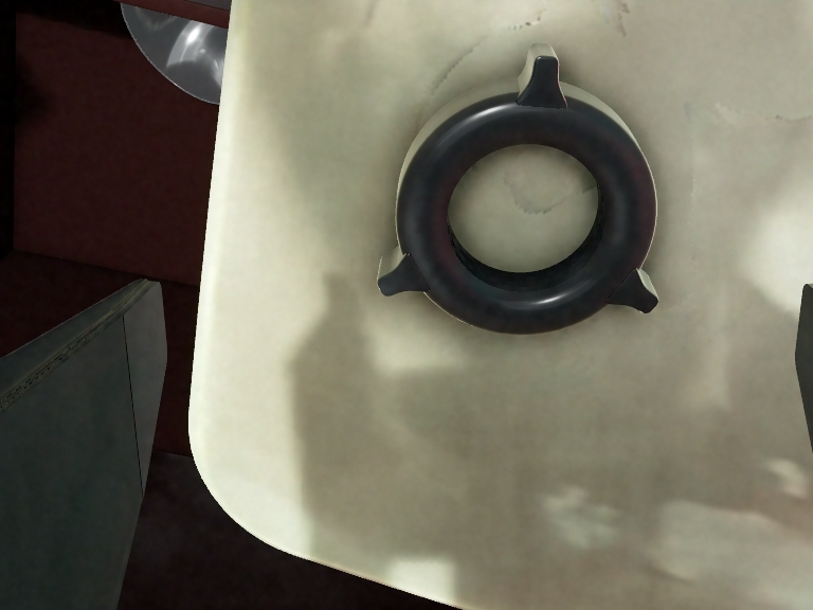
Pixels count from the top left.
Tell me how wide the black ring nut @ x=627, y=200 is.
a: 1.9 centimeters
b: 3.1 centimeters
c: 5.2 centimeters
c
